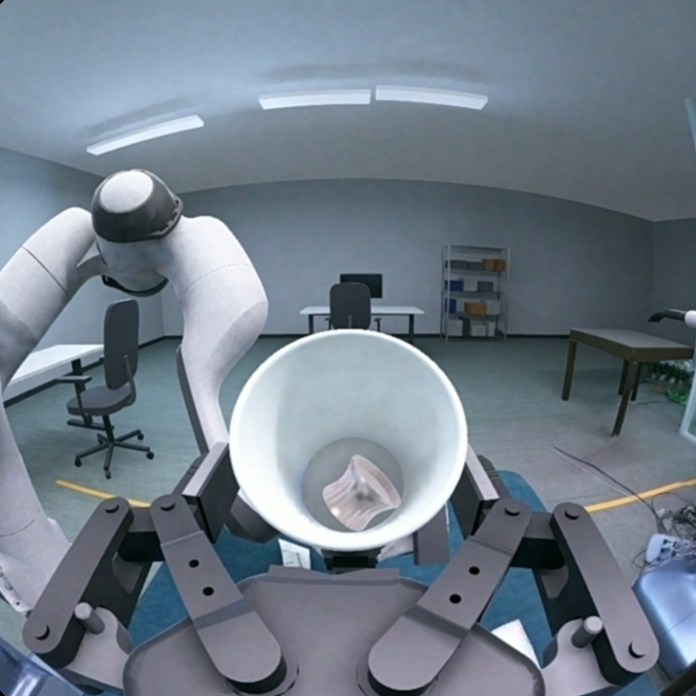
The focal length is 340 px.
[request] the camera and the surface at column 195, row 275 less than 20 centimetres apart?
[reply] nope
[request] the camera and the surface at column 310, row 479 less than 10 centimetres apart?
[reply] nope
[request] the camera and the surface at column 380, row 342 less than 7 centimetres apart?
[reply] nope
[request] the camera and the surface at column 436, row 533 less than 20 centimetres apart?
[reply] nope
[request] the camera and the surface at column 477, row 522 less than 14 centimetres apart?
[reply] yep
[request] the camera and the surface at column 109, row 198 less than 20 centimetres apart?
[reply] nope
